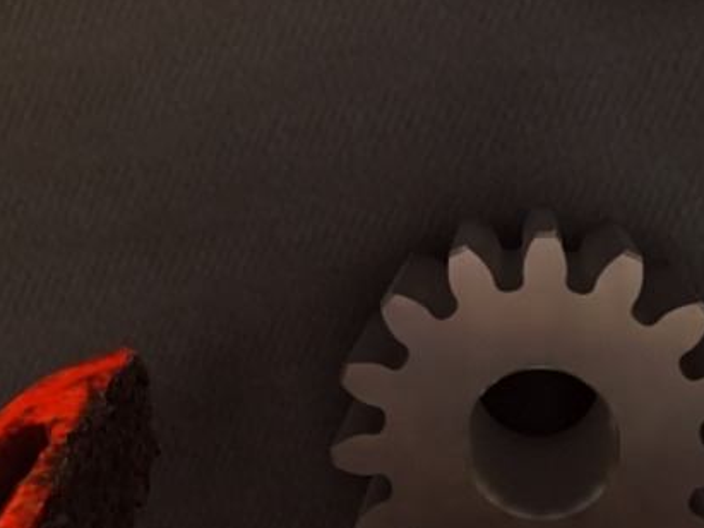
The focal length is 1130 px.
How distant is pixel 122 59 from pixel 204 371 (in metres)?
0.040

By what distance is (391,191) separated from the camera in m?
0.136

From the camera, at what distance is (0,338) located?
147mm

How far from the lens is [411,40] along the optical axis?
133 millimetres

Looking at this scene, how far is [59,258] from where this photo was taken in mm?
144

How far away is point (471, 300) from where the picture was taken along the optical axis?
0.111 meters

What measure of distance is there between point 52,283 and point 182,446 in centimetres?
2.6

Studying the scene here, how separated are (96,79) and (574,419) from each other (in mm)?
72

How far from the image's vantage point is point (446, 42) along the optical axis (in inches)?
5.20

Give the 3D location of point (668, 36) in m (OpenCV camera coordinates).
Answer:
(0.037, -0.027, 0.128)

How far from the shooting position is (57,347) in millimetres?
146

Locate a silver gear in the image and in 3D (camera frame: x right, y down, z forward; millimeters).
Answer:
(507, 318), at (15, 5, 111)

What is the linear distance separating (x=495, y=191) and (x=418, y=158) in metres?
0.010

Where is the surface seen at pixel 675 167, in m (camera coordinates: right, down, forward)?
(0.038, -0.011, 0.131)

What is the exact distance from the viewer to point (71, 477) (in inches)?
3.15
